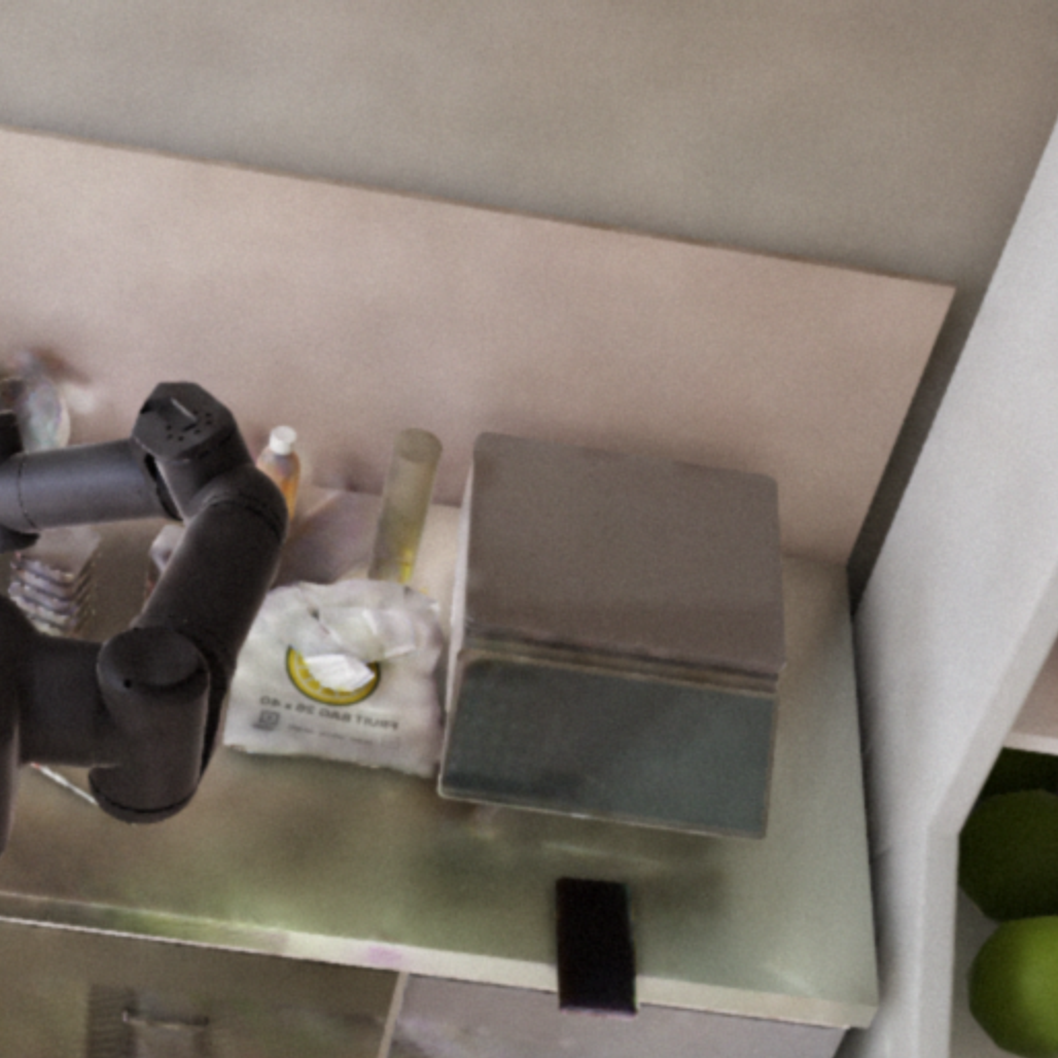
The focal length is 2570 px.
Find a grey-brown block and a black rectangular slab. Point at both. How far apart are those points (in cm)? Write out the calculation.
Grey-brown block: at (554, 577), depth: about 261.9 cm
Black rectangular slab: at (591, 908), depth: about 253.9 cm
Offset in the image plane: about 33.0 cm
Depth offset = 261.9 - 253.9 = 8.0 cm
Total distance = sqrt(offset in the image plane^2 + depth offset^2) = sqrt(33.0^2 + 8.0^2) = 34.0 cm
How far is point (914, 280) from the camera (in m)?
2.645
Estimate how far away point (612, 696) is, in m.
2.563
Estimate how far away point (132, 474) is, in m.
2.264
